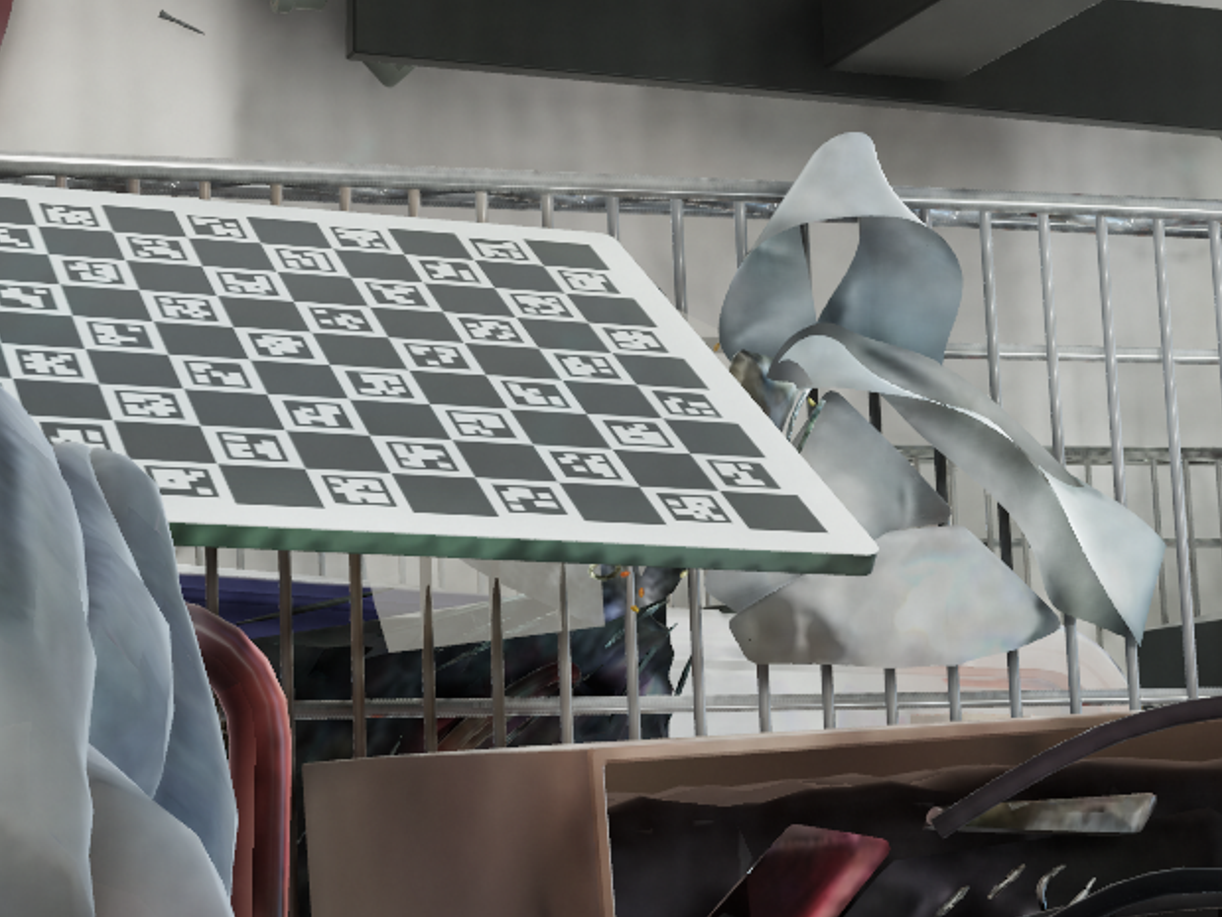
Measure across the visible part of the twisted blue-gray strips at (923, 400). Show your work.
Physical size ≈ 16.5 cm
Edges: (770, 221), (1124, 636)
Size in the image = √((1124 - 770)² + (636 - 221)²) = 545 px
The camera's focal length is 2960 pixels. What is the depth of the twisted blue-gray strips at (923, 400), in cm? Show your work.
Depth = focal length × physical size / size in the image = 2960 × 16.5 / 545 = 89.6 cm
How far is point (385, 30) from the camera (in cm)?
153.0
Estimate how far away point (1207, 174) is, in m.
1.763
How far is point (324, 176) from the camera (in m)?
0.822
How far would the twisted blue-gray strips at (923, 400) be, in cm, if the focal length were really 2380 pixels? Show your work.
Depth = focal length × physical size / size in the image = 2380 × 16.5 / 545 = 72.1 cm
